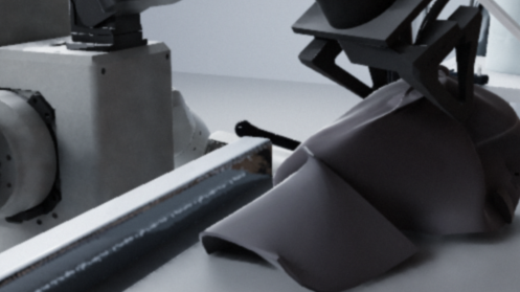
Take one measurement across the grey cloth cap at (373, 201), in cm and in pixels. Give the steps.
True size ≈ 11.4 cm
Opposite edges: (339, 117), (398, 263)
Apparent size = √((398 − 339)² + (263 − 117)²) = 157 px
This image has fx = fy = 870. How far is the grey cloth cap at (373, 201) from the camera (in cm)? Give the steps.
Distance = focal length × true size ÷ apparent size = 870 × 11.4 ÷ 157 = 63.2 cm
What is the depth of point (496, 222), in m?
0.687
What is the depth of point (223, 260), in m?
0.634
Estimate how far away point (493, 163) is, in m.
0.706
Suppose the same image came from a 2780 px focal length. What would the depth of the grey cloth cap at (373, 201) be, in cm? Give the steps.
Distance = focal length × true size ÷ apparent size = 2780 × 11.4 ÷ 157 = 201.9 cm
